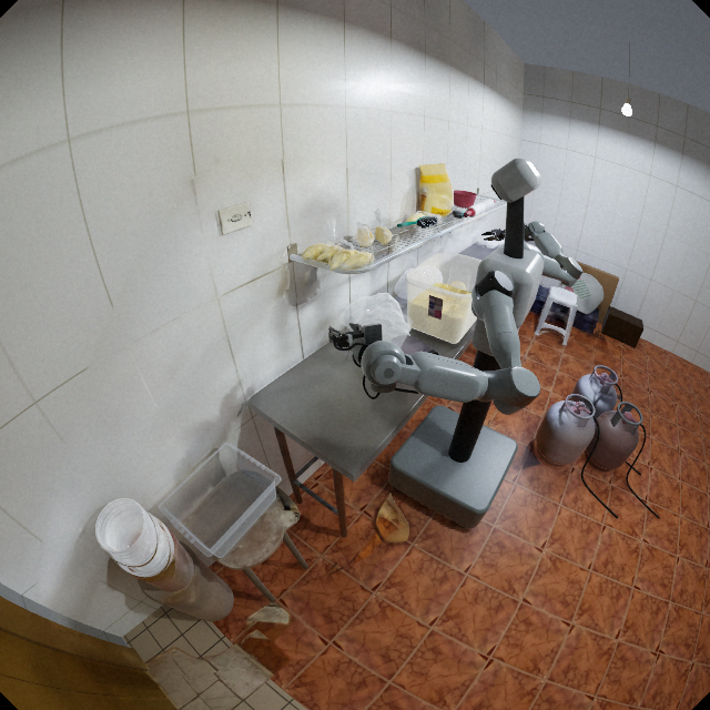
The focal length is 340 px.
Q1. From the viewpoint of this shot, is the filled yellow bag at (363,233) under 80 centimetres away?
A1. no

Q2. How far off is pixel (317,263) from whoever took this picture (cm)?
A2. about 111 centimetres

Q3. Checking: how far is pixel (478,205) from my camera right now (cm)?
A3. about 182 centimetres

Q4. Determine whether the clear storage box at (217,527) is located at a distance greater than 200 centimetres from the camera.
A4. no

